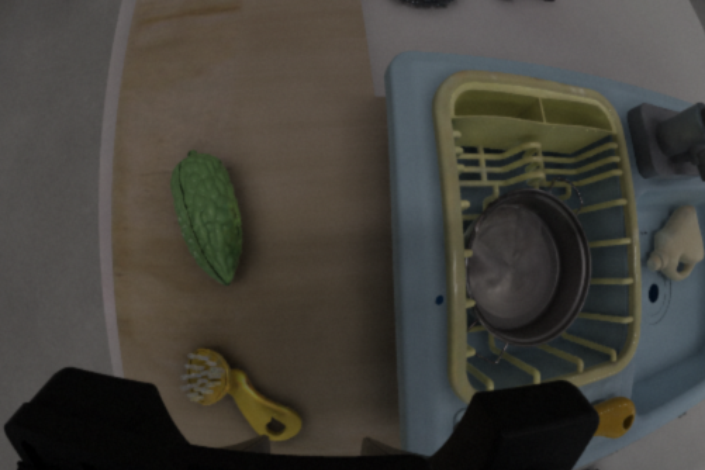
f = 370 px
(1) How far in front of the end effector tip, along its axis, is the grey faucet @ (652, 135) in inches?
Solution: approximately 2.9 inches
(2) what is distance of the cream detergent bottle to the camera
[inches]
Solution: approximately 8.6 inches
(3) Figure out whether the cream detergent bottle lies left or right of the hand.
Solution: right
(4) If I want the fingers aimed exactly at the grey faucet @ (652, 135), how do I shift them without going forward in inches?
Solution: right: 8.9 inches, up: 5.5 inches
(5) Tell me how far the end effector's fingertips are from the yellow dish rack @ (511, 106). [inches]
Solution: approximately 8.4 inches
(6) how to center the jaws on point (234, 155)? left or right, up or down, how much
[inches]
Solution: left: 2.5 inches, up: 4.2 inches
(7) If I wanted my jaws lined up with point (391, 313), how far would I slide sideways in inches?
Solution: right: 2.1 inches
